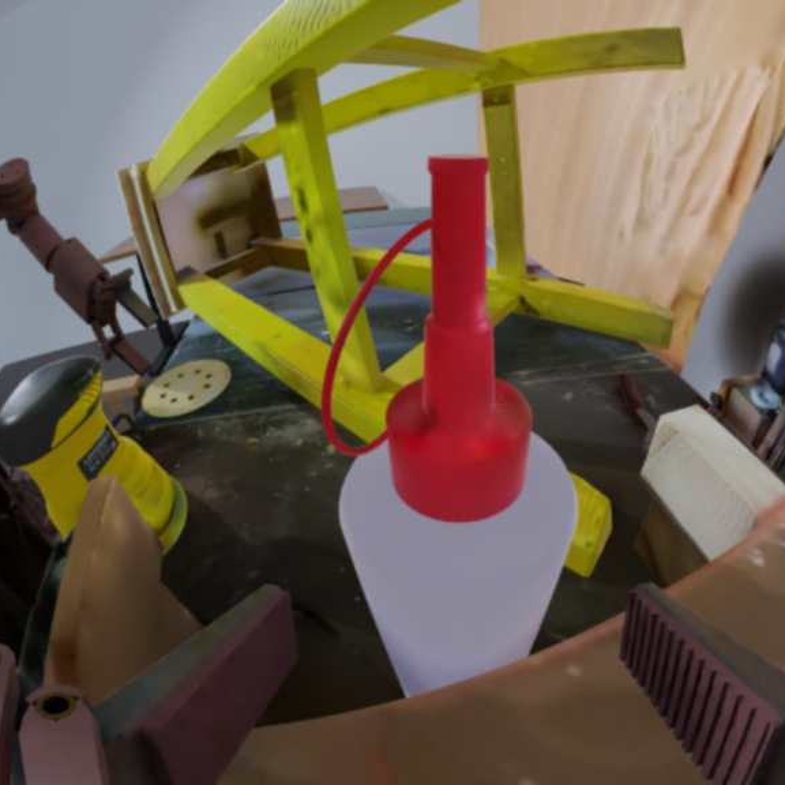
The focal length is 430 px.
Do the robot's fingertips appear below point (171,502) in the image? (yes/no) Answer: Yes.
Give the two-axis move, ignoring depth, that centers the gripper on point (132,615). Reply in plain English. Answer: 5.8 inches left and 1.7 inches down should do it.
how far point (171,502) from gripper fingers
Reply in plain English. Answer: About 11.3 inches from point (171,502).
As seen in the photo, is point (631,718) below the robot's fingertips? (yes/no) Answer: Yes.
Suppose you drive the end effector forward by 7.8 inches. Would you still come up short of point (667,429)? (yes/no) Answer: No.
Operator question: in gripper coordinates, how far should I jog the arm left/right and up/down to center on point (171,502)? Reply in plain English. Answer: To line the gripper up with point (171,502) in its own frame, it should move 8.8 inches left and 0.8 inches down.
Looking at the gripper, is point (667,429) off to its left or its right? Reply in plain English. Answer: Should be right.
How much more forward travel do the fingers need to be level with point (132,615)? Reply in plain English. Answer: Roughly 1.6 inches ahead of the tips.
